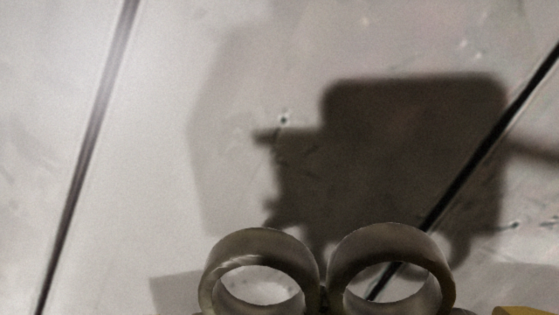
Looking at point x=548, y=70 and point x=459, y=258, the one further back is point x=459, y=258.
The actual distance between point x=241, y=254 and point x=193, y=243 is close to 6 cm.
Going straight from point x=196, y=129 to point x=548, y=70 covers 9 cm.
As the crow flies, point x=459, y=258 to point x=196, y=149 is 8 cm.
